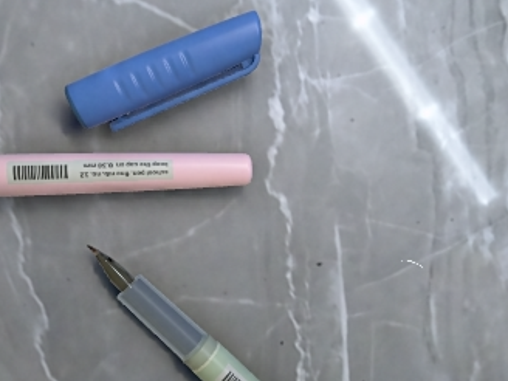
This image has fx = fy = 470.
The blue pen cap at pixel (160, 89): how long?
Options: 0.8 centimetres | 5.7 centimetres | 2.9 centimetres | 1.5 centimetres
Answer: 5.7 centimetres
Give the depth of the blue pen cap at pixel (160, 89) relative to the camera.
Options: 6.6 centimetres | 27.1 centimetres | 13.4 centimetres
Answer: 13.4 centimetres
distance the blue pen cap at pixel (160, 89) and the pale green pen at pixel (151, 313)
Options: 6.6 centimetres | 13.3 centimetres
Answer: 6.6 centimetres
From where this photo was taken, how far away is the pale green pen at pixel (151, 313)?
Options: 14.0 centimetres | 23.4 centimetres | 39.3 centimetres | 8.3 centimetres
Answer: 14.0 centimetres
